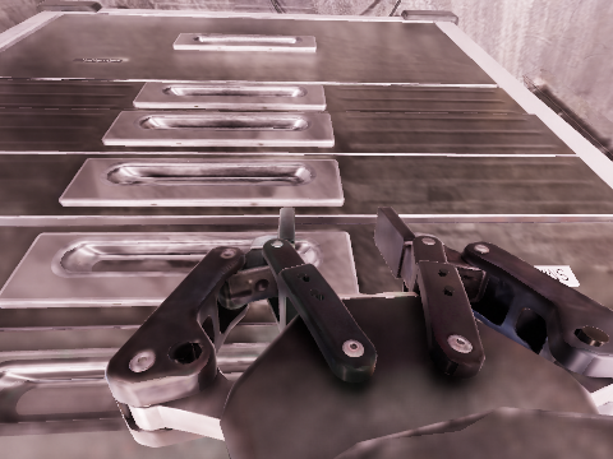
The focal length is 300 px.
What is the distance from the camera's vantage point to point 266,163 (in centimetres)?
24.0

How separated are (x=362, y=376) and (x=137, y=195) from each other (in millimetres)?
204

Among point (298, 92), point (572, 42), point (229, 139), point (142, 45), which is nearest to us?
point (229, 139)

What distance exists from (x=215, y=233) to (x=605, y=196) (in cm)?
29.9

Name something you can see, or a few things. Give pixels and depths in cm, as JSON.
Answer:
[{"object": "drawer", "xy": [432, 185], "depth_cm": 23.7}]

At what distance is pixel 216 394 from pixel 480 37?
941 millimetres

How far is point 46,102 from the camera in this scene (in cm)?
30.6

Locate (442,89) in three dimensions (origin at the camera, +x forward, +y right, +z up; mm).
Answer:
(359, 162, 167)

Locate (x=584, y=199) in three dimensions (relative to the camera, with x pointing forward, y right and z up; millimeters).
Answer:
(234, 215, 23)

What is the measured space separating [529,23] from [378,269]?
87.6 cm

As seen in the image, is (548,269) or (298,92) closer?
(548,269)

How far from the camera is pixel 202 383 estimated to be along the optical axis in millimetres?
69

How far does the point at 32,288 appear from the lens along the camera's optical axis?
16.4 centimetres

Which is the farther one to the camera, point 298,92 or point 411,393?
point 298,92

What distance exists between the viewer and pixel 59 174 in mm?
229

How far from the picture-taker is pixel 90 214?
0.668ft

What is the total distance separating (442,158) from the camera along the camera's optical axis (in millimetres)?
262

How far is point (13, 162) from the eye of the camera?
0.235 metres
